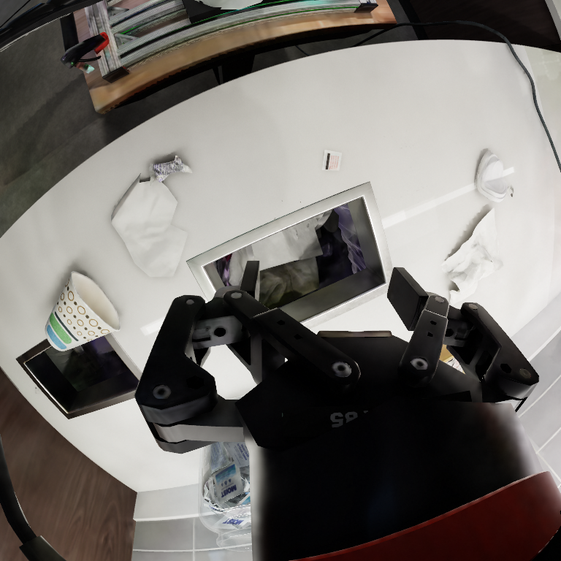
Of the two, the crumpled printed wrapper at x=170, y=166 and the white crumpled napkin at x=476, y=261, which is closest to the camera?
the crumpled printed wrapper
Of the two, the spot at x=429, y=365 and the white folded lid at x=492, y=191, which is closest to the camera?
the spot at x=429, y=365
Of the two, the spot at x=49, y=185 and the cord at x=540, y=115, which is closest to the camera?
the cord at x=540, y=115
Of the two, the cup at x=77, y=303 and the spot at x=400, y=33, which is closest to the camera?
the cup at x=77, y=303
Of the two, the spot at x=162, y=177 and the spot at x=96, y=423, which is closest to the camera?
the spot at x=162, y=177
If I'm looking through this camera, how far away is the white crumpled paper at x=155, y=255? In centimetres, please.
It's roughly 35.4 cm from the lens.
